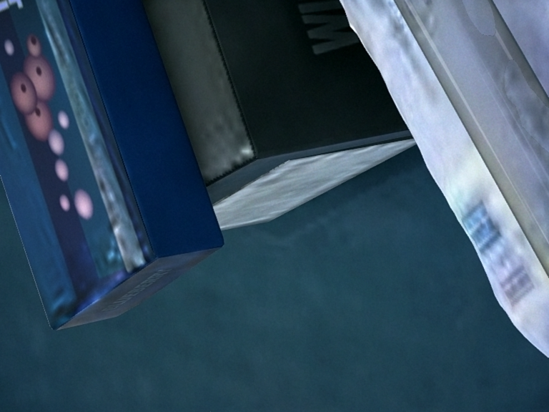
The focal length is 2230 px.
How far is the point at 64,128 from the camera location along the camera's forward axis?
591 mm

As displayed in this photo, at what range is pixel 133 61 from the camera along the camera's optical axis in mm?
586

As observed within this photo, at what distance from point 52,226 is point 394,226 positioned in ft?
0.34

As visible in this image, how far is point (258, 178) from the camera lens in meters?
0.60

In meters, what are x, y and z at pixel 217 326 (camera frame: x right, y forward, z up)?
(-0.018, 0.721, -0.039)

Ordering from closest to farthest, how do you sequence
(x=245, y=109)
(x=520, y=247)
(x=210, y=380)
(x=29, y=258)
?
1. (x=520, y=247)
2. (x=245, y=109)
3. (x=29, y=258)
4. (x=210, y=380)

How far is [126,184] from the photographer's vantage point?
1.882 ft

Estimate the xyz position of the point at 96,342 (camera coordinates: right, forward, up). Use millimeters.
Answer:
(-62, 777, -48)

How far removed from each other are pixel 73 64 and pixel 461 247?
0.407 ft

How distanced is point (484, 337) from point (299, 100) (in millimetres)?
94

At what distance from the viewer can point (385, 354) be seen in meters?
0.66

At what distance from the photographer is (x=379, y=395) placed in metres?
0.67

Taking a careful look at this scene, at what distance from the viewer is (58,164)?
596mm

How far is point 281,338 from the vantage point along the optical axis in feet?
2.29

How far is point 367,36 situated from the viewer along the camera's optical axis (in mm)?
566

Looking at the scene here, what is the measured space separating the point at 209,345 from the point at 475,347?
0.407 ft

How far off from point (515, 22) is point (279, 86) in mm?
83

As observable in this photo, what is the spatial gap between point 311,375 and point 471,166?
167 mm

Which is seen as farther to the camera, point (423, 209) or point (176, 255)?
point (423, 209)

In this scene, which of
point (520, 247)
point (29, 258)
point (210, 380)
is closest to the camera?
point (520, 247)

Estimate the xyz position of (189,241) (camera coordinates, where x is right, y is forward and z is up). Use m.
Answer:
(-0.022, 0.576, -0.009)

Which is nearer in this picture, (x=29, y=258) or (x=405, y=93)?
(x=405, y=93)

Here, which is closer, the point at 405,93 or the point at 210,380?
the point at 405,93
